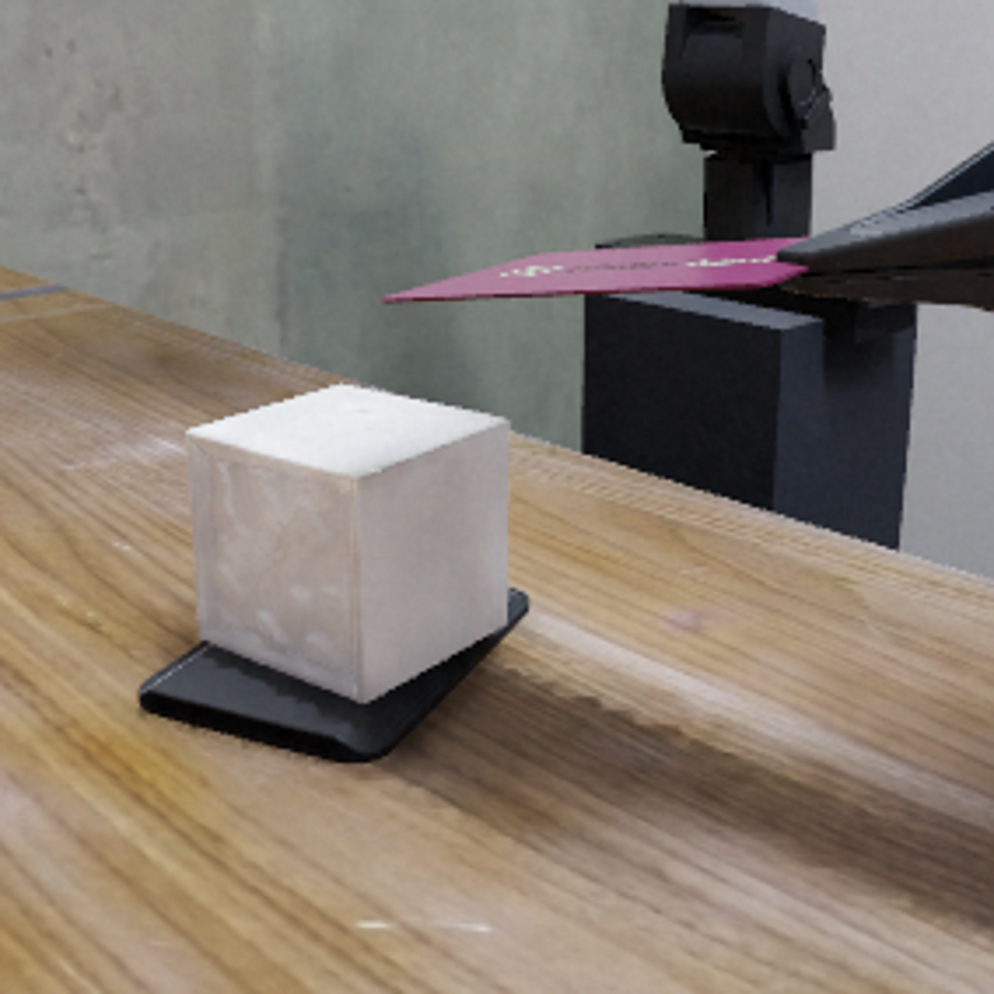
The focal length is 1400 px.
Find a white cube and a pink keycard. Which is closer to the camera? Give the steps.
White cube: pixel (302, 530), depth ≈ 29.8 cm
Pink keycard: pixel (621, 274), depth ≈ 25.3 cm
Compare the depths: 25.3 < 29.8
Answer: pink keycard
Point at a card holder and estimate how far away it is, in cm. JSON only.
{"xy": [309, 722], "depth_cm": 28.8}
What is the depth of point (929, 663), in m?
0.32
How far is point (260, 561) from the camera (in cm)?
31.1
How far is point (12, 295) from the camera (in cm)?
79.1
